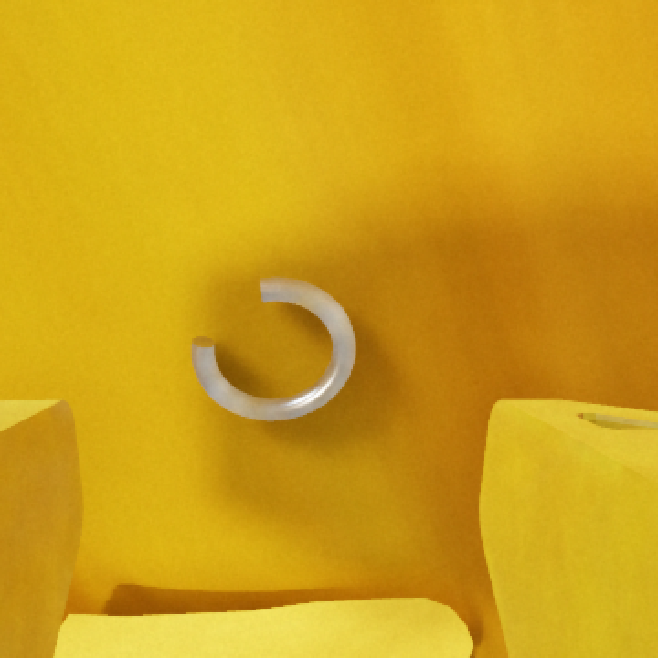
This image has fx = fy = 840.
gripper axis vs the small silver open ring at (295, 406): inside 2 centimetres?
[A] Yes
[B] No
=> A
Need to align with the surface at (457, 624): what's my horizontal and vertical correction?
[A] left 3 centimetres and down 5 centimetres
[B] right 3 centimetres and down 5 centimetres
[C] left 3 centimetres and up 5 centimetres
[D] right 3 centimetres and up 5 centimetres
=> B
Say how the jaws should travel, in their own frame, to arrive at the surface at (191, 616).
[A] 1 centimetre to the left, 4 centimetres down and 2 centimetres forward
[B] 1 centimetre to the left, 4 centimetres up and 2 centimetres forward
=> A
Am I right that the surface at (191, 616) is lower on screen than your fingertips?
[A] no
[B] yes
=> B
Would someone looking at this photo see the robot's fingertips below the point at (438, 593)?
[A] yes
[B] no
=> B
